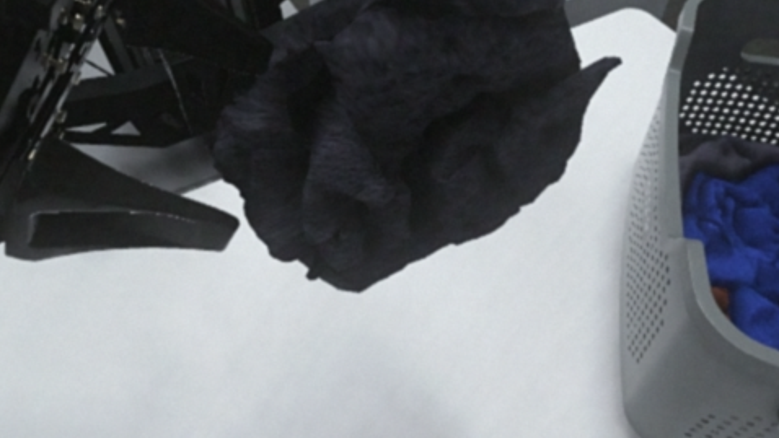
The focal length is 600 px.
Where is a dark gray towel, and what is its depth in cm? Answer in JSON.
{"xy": [344, 166], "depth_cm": 22.7}
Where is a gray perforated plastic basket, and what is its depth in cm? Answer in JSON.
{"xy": [673, 359], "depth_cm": 38.5}
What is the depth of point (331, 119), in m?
0.23
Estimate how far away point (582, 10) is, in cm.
134.4
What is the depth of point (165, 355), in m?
0.51
